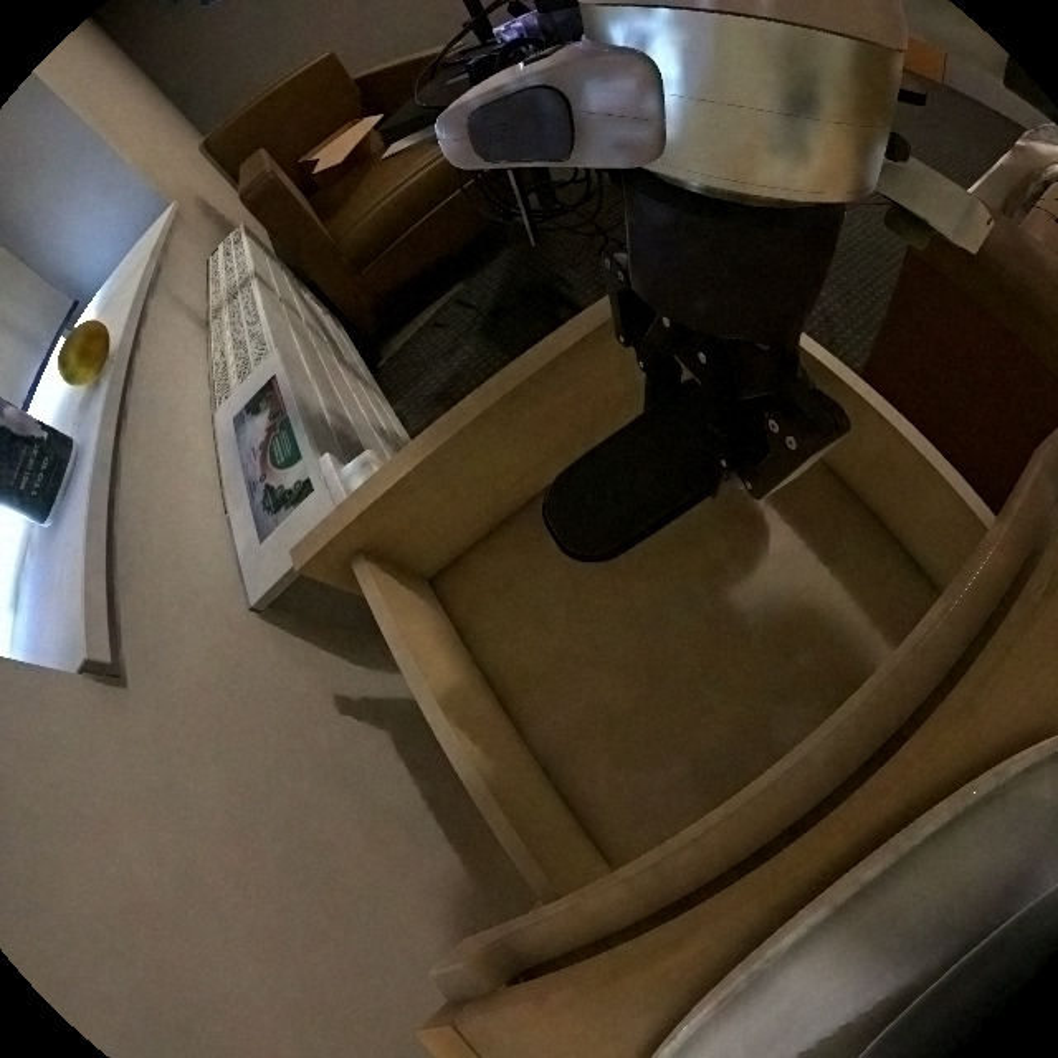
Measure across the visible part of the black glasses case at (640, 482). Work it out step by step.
Physical size ~ 5.9 cm
Edge pixels: (608, 436), (669, 522)
Size in pixels = sqrt((669 - 608)**2 + (522 - 436)**2) = 105 px
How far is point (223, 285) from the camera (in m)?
0.670
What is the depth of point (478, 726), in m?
0.265
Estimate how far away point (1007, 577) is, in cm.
11.7
